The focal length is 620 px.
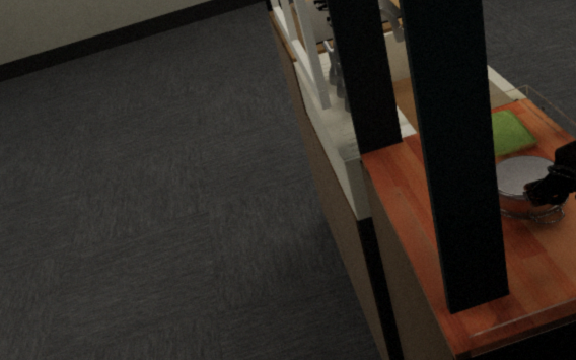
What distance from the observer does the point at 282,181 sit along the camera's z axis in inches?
85.20

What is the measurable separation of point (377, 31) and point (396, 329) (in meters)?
0.594

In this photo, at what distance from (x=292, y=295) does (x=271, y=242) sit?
247mm

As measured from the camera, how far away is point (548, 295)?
64.7 centimetres

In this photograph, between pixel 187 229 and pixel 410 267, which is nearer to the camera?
pixel 410 267

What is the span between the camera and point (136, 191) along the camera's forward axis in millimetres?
2353

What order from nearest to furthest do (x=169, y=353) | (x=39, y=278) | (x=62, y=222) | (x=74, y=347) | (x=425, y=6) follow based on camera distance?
1. (x=425, y=6)
2. (x=169, y=353)
3. (x=74, y=347)
4. (x=39, y=278)
5. (x=62, y=222)

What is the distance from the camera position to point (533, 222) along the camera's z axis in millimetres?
737

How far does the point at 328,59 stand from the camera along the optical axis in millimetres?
1267

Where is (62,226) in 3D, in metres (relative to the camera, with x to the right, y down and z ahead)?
(-0.823, 0.170, 2.282)

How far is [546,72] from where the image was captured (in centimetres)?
230.6

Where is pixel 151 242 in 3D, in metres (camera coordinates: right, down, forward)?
(-0.450, 0.207, 2.064)

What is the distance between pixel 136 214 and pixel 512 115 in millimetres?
1584

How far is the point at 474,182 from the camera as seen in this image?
0.579 m

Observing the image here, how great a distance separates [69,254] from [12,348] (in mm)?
395

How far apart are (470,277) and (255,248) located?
1304 millimetres

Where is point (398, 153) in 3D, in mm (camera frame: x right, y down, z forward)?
(163, -39, 922)

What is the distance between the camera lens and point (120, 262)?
2022 mm

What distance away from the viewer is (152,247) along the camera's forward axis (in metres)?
2.040

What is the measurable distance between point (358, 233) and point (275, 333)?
0.662 metres

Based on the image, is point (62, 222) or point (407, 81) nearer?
point (407, 81)

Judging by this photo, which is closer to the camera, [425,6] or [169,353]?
[425,6]

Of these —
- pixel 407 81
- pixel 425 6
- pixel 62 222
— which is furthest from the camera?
pixel 62 222
